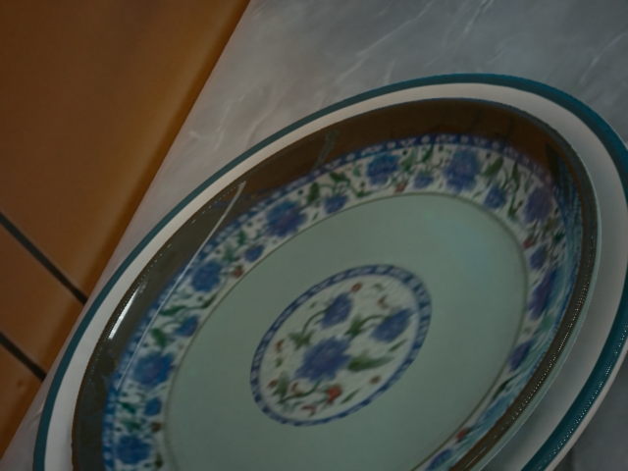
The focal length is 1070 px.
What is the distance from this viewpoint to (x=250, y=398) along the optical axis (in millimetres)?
282

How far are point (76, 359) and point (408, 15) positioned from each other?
17.7cm

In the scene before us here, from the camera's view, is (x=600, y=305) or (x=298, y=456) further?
(x=298, y=456)

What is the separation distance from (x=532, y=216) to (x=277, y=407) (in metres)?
0.081

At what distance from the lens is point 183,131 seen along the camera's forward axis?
17.52 inches

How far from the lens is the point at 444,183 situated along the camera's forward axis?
29.8 cm

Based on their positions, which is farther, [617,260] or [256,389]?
[256,389]

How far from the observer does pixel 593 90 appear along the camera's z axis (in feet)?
1.013

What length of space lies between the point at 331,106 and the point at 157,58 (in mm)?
150

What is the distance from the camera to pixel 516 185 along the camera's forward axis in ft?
0.907

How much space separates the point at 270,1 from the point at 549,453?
320mm

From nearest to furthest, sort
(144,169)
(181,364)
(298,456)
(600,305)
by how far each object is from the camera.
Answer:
(600,305) < (298,456) < (181,364) < (144,169)

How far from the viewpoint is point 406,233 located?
294mm

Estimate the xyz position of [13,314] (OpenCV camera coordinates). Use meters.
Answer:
(-0.108, 0.028, 0.386)

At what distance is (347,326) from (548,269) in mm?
57

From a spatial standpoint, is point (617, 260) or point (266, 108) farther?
point (266, 108)

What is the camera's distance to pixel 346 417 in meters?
0.258

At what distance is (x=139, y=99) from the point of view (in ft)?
1.497

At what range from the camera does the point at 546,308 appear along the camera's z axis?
0.242 m

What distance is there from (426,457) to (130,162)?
24.7cm

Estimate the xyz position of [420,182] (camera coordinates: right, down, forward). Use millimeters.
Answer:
(30, -15, 305)

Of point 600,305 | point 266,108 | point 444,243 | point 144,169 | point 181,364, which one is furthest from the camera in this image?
point 144,169

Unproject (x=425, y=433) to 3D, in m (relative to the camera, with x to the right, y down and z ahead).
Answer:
(0.025, 0.044, 0.241)
